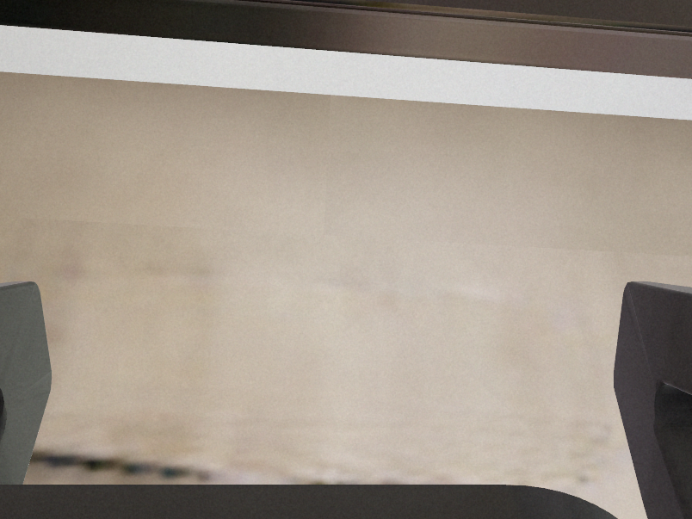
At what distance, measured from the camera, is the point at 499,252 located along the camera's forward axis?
1.167 m

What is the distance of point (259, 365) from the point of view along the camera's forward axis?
1.068m

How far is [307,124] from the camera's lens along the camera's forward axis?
1252 mm

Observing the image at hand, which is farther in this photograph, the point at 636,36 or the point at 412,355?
the point at 412,355

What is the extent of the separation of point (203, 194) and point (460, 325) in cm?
36.8

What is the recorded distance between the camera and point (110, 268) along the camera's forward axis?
1119 mm

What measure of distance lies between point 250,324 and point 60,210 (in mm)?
288

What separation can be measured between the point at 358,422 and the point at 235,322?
0.189 metres

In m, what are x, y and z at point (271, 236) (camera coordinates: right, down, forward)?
(-0.094, -0.029, 1.158)

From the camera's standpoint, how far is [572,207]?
1210 millimetres

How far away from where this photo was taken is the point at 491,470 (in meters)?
1.023

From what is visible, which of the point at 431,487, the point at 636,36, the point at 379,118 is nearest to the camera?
the point at 431,487

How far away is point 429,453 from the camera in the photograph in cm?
102.8

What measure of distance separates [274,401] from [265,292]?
5.55 inches

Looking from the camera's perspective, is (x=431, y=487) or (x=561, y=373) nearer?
(x=431, y=487)

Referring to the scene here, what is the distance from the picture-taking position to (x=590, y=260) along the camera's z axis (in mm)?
1170

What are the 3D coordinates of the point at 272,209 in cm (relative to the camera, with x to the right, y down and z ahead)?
(-9.4, -6.4, 117.8)

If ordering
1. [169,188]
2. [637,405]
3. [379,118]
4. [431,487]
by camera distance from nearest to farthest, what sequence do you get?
[431,487] → [637,405] → [169,188] → [379,118]

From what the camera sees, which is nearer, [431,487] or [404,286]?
[431,487]

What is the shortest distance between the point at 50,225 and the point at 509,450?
24.30 inches

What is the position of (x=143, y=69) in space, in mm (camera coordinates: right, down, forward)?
(-276, -259, 1249)

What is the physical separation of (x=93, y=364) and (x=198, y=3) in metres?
0.792

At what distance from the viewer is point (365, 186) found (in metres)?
1.206
